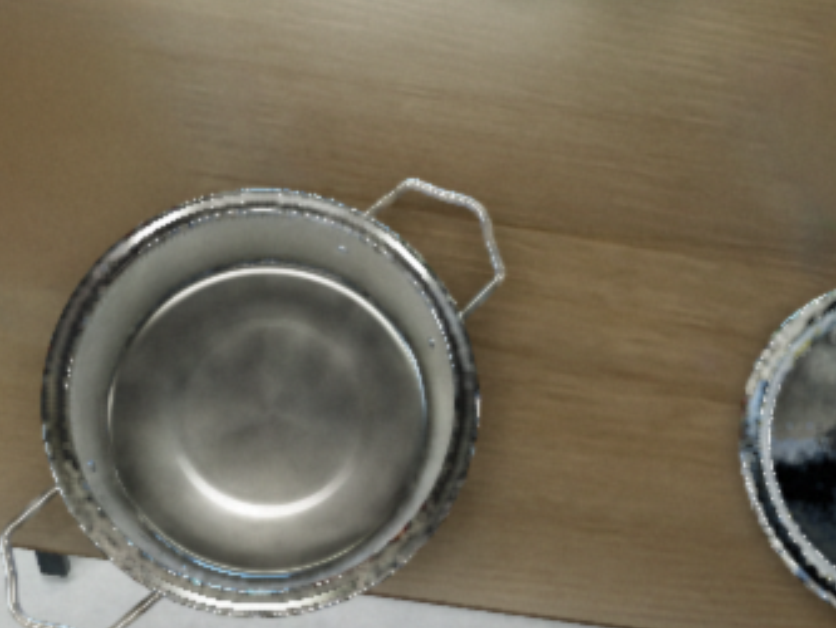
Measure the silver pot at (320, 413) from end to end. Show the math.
True size: about 9.9 cm
Edges: (43, 425), (479, 399)
Size in pixels = sqrt((479 - 43)^2 + (425 - 399)^2) = 437 px
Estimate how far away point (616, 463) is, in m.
0.209
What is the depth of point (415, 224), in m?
0.217
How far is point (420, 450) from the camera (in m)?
0.204
